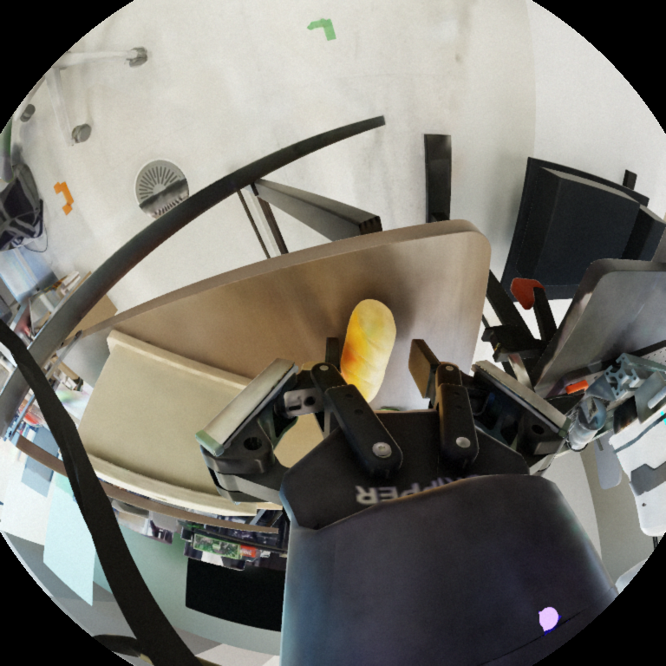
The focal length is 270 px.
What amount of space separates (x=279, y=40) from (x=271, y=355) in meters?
0.816

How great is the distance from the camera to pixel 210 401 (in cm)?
18.9

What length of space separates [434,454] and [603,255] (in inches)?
41.28

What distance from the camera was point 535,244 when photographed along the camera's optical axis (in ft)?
1.957

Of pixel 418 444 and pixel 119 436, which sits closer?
pixel 418 444

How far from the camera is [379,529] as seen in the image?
0.113 feet

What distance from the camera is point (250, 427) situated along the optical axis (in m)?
0.082

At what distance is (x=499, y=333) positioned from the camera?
0.929 feet

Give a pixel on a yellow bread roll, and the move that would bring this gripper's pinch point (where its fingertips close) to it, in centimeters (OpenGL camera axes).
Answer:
(355, 359), offset (-1.3, -0.5, 1.2)

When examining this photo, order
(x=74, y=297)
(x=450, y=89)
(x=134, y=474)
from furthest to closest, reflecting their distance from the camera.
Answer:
(x=450, y=89), (x=74, y=297), (x=134, y=474)

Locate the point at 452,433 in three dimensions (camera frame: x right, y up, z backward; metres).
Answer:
(0.038, -0.032, -0.075)

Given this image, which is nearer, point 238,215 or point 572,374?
point 572,374

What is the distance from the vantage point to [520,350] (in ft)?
0.867

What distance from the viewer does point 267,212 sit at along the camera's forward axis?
16.98 inches

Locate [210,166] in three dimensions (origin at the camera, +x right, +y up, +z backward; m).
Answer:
(-0.380, 0.514, -0.656)

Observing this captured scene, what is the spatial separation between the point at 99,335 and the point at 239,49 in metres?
0.795

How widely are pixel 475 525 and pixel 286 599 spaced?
4.0 cm

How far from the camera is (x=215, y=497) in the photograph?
143 mm
